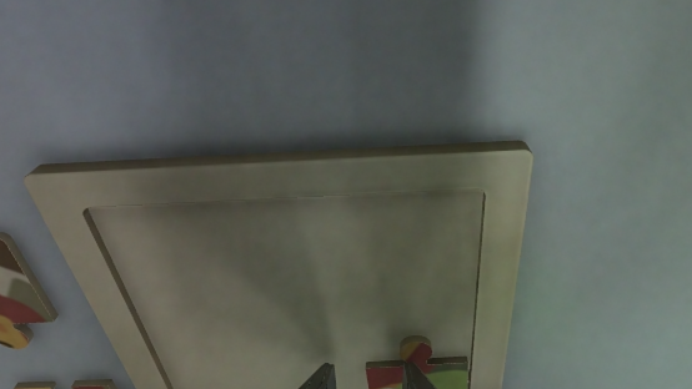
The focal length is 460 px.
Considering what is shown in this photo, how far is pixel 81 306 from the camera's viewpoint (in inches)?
5.24

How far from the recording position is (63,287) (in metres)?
0.13

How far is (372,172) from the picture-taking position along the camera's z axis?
0.10m

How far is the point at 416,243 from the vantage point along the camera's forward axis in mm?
111

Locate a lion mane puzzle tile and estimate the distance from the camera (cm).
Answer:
(19, 296), 12.8 cm

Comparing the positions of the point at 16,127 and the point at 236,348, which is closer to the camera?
the point at 16,127

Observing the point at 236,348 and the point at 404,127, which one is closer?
the point at 404,127

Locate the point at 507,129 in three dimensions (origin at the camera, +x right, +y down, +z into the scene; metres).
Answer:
(0.035, -0.014, 0.095)

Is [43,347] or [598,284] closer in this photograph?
[598,284]

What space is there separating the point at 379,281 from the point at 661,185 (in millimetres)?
71

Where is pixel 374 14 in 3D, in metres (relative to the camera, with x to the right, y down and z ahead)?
(0.005, -0.034, 0.084)

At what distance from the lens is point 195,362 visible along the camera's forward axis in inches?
5.52

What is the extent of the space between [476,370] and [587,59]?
0.09 meters

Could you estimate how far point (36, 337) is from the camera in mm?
141

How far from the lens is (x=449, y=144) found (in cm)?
9.7

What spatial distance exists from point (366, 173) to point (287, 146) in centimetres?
1.8

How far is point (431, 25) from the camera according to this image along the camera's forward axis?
8.4cm

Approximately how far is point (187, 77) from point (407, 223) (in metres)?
0.06
